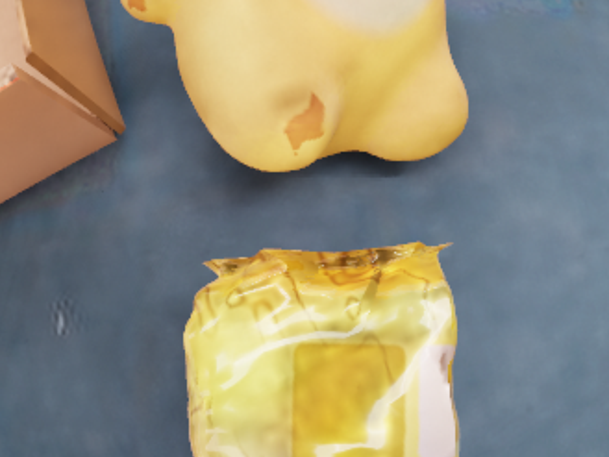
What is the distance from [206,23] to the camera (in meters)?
0.190

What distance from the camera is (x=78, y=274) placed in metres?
0.280

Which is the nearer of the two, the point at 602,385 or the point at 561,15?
the point at 602,385

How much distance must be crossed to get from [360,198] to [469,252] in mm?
61

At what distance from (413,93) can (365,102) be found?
23mm

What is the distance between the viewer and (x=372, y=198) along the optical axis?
0.274 meters

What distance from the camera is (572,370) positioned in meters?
0.254

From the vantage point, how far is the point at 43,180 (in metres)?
0.289

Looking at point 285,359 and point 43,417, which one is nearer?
point 285,359

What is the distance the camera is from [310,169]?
10.94 inches

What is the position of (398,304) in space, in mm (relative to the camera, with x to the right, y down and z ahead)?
(19, 15, 109)

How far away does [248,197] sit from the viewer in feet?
0.913

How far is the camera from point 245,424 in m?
0.110

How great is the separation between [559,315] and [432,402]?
0.188m

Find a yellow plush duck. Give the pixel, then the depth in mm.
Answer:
(328,36), 183 mm

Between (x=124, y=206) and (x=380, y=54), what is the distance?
160 millimetres

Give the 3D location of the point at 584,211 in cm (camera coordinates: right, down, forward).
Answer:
(14.7, -1.2, 26.5)

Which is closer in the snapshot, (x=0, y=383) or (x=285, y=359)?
(x=285, y=359)
